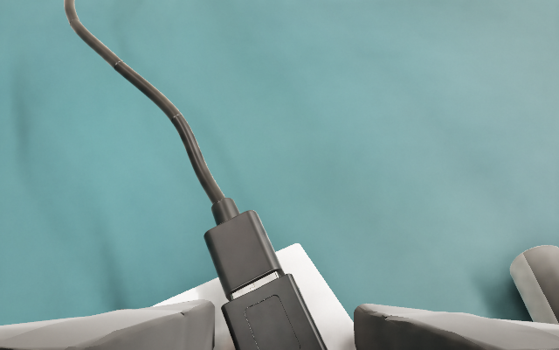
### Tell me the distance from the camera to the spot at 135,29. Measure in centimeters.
Depth: 28.8 cm.

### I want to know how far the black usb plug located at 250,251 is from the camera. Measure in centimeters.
About 13.6 cm from the camera.

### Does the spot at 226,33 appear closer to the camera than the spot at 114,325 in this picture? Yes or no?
No.

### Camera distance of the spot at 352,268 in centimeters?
Looks like 18.5 cm.

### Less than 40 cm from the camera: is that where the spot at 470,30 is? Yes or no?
Yes.

